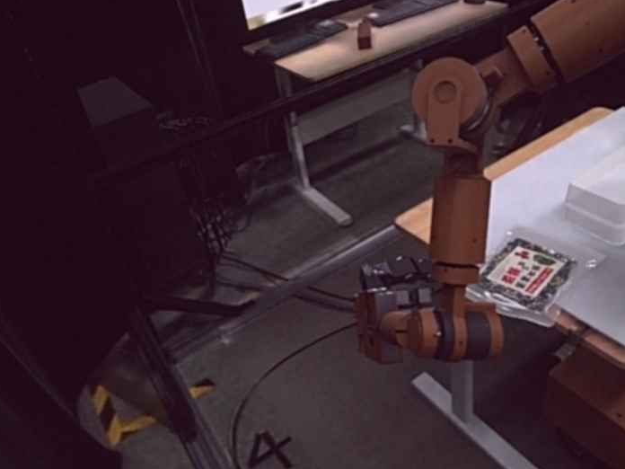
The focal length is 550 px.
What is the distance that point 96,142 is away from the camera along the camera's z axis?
1.774 meters

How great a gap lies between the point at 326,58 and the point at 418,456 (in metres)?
1.390

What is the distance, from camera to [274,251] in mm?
2362

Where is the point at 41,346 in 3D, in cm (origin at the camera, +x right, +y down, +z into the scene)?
(-84.8, 35.0, 173.5)

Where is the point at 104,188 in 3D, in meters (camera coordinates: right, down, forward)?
(-0.582, -0.130, 1.541)

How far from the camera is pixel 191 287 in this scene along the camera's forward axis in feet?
7.389

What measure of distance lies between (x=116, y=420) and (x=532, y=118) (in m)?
2.124

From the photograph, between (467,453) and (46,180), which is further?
(46,180)

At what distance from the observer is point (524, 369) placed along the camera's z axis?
1673mm

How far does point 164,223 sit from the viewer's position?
80.89 inches

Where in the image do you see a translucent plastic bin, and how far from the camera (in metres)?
(623, 190), 1.086 metres

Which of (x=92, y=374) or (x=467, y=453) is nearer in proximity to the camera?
(x=467, y=453)

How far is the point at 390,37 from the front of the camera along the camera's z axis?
212.3cm

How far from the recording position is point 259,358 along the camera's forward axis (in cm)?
188.7

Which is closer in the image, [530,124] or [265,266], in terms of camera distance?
[265,266]

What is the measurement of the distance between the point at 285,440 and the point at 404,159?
64.78 inches

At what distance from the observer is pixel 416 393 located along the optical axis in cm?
166.8

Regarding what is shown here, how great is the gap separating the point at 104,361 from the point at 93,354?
6.0cm
